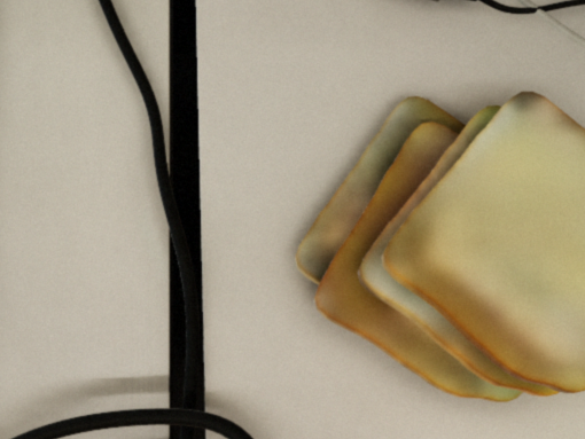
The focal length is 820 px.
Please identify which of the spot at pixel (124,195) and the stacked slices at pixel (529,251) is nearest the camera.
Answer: the stacked slices at pixel (529,251)
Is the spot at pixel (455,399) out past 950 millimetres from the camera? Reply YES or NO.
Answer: NO
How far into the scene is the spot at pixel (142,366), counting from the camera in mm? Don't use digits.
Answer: three hundred eighty-eight millimetres
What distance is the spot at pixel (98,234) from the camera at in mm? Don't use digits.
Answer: four hundred four millimetres
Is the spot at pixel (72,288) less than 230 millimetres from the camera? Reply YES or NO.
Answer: NO
